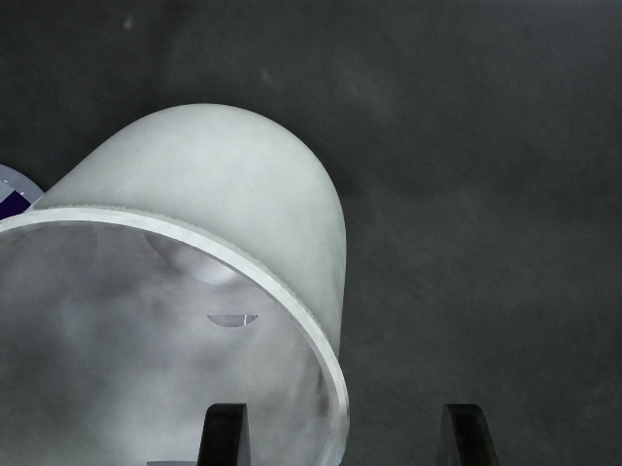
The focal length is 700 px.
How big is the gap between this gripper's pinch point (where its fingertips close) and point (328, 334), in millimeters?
20

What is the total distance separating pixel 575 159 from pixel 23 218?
0.154 metres

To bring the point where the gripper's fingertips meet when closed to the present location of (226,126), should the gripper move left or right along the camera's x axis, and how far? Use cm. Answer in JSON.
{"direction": "left", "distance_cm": 2.7}

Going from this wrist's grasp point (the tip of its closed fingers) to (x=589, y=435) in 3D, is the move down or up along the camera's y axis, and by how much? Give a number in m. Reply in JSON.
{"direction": "down", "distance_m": 0.037}

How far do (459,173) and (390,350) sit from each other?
74 millimetres

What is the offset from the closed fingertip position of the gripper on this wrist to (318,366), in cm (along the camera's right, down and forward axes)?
(-0.4, -0.6, 3.6)

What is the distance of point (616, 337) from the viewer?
0.777 ft

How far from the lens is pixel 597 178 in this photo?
0.684 feet

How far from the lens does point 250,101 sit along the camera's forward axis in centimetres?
21.1

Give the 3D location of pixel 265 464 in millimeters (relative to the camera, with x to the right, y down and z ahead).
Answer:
(-11, 56, 169)

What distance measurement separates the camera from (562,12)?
0.186 metres

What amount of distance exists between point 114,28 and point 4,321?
0.091m

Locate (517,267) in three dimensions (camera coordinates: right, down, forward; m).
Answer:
(0.067, 0.011, 0.228)

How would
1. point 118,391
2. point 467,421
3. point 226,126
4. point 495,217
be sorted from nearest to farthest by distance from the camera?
point 467,421
point 226,126
point 118,391
point 495,217

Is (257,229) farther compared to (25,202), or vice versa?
(25,202)

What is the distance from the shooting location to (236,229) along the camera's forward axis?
0.136 meters

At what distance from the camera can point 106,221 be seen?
4.82 inches

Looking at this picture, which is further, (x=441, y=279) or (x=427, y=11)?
(x=441, y=279)

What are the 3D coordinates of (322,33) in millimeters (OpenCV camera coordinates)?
(3, -56, 198)

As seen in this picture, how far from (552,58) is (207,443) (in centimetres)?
13.9

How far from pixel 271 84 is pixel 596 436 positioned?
0.176 m

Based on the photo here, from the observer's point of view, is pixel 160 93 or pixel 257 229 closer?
pixel 257 229

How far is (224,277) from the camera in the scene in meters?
0.233

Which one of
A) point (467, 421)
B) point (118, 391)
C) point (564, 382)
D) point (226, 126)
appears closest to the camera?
point (467, 421)

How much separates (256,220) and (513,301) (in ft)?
0.406

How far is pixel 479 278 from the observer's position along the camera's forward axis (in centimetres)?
23.2

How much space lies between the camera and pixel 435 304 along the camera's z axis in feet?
0.788
